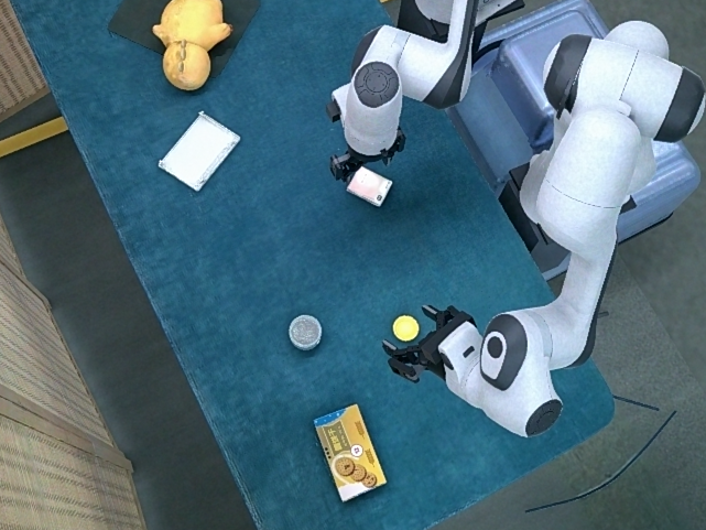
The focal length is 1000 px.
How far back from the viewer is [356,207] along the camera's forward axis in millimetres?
1983

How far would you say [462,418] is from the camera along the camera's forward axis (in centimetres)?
186.8

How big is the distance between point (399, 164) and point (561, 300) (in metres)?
0.612

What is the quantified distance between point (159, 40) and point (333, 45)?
1.188 ft

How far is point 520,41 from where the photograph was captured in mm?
2078

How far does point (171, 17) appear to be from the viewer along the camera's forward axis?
198.9 cm

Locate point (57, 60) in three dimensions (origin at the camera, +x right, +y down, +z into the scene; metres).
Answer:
(-0.607, -0.421, 2.049)

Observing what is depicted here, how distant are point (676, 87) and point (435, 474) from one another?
2.815 feet

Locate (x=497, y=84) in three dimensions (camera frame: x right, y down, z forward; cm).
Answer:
(31.6, -39.6, 218.1)

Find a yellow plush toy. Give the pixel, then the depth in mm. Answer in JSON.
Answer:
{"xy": [188, 28], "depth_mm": 1979}

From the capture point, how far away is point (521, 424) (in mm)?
1433

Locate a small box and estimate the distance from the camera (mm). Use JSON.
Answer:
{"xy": [369, 191], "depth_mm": 1967}

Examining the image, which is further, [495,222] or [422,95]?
[495,222]

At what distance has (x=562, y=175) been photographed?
1.308m

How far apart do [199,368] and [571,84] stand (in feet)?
2.982

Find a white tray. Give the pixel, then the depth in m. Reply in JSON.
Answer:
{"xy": [189, 160], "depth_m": 1.994}

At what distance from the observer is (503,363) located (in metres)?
1.425

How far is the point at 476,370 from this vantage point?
1506mm

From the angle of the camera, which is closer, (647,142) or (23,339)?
(647,142)

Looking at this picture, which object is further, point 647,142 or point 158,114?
point 158,114
